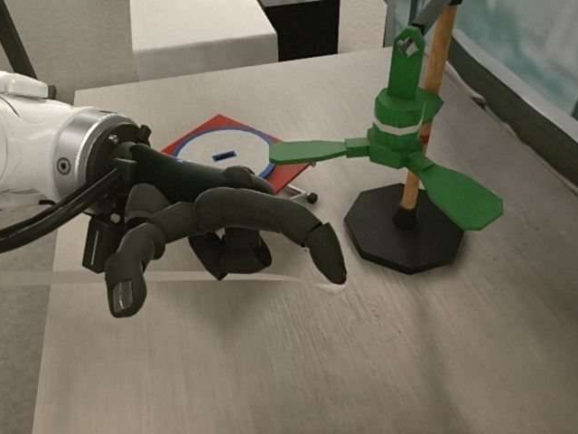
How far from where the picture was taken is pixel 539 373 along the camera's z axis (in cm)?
46.3

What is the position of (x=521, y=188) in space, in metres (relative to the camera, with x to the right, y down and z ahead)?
(0.333, -0.041, 0.665)

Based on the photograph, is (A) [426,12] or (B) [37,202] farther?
(B) [37,202]

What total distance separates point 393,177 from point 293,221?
44.7 centimetres

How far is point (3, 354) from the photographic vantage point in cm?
133.3

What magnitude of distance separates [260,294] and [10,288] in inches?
50.69

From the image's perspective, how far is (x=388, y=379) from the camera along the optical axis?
18.27 inches

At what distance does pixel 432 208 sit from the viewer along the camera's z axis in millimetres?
618

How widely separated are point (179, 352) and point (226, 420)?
0.09m

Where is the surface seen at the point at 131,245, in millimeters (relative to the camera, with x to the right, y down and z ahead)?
(-93, 17, 280)

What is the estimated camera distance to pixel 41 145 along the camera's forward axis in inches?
13.22

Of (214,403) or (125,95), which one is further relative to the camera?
(125,95)

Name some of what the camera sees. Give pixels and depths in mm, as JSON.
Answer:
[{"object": "fan blade", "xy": [475, 203], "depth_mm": 336}, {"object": "fan motor", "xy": [387, 130], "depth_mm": 362}]

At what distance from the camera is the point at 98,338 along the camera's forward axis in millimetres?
508

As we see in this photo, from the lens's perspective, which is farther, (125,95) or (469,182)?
(125,95)

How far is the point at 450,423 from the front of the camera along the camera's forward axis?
431 millimetres

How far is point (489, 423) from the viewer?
1.410 ft

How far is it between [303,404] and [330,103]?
55.6cm
